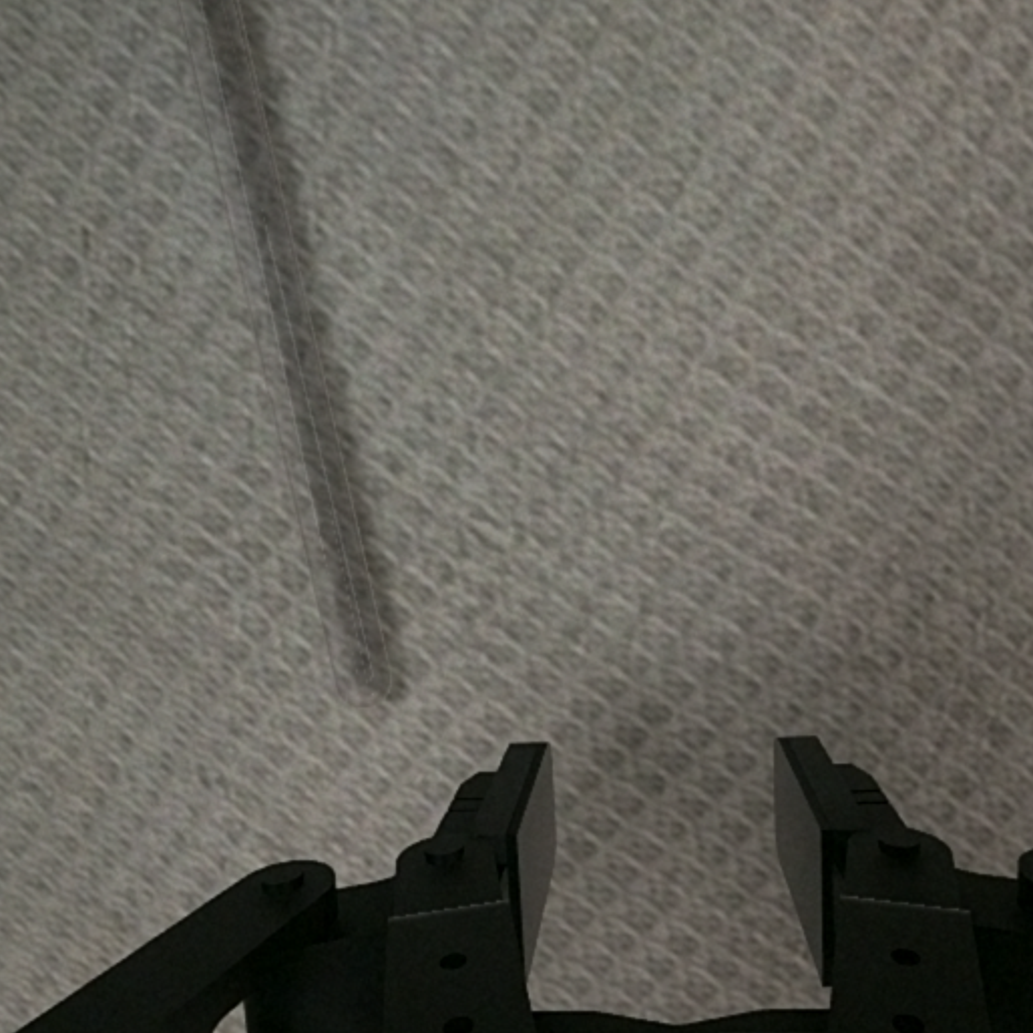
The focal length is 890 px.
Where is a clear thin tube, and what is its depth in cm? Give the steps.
Position in the image: (258, 234)
Edge pixels: (253, 334), (311, 320)
Span in the image = √((311 - 253)² + (334 - 320)²) = 60 px
Actual span ≈ 1.3 cm
Depth = focal length × actual span / span in the image = 890 × 1.3 / 60 = 19.3 cm
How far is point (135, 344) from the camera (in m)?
0.213
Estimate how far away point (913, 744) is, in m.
0.216
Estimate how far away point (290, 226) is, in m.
0.209
